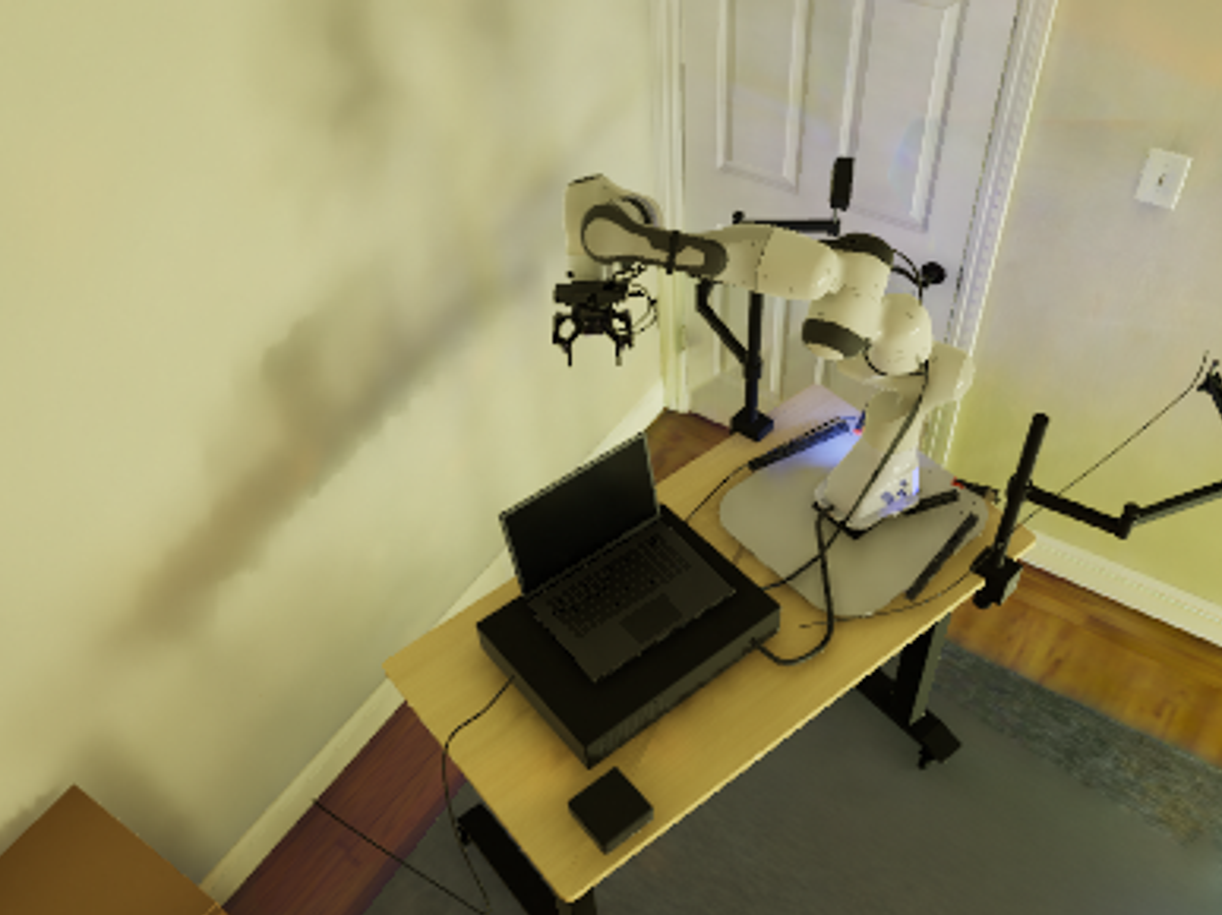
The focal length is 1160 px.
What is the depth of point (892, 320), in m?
1.952
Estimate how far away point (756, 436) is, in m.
2.620
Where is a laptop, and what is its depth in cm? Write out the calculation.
Position in the image: (620, 629)
Endpoints: (562, 477), (658, 643)
Apparent size = sqrt((658 - 562)^2 + (643 - 477)^2) = 192 px
Physical size: about 36.2 cm
Distance from the camera = focal length * physical size / apparent size = 1160 * 36.2 / 192 = 218.7 cm
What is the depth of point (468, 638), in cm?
237.2
